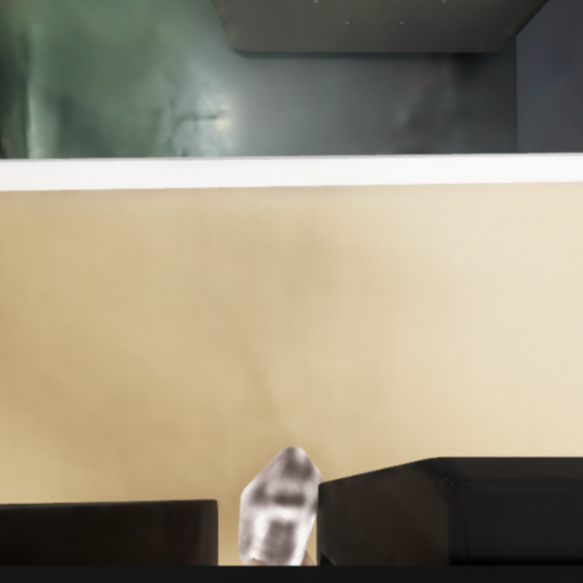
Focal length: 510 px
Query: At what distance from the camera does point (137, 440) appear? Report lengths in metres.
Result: The estimated depth of point (137, 440) from the camera is 0.112 m.
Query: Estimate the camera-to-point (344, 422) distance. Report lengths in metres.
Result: From the viewpoint of this photo, point (344, 422) is 0.109 m away.
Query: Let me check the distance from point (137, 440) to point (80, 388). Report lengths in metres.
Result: Between point (137, 440) and point (80, 388), the distance is 0.017 m.
